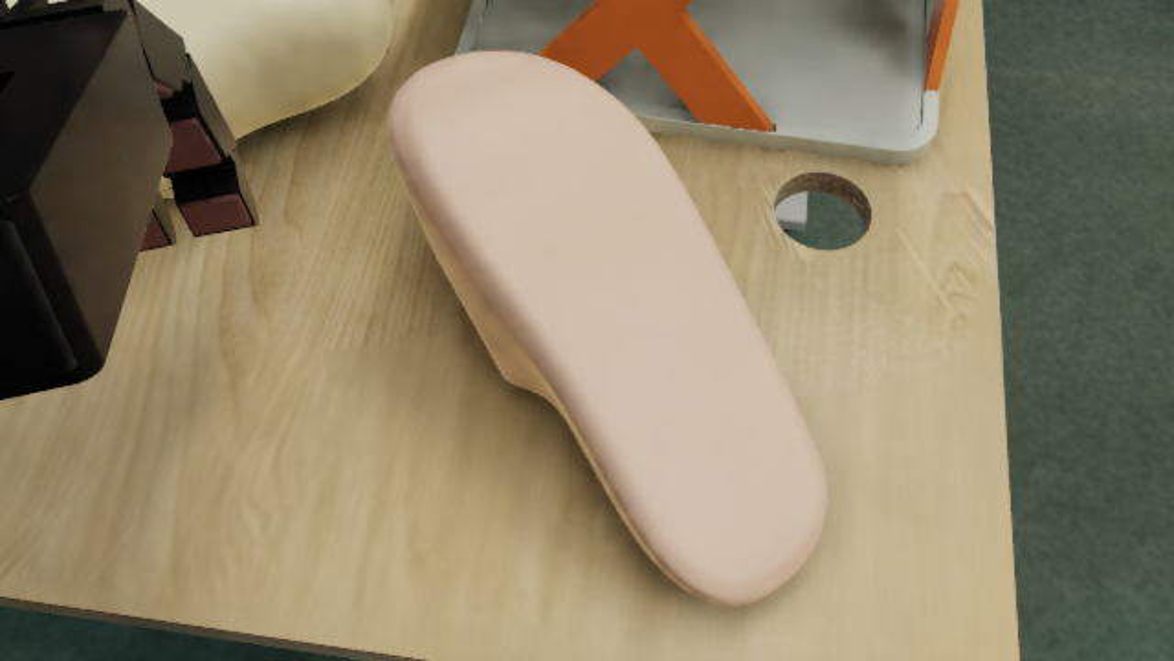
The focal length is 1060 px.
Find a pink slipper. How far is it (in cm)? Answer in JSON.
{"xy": [598, 338], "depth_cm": 41.9}
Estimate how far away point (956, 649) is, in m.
0.43
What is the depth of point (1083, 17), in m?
1.50
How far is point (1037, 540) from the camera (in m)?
1.11
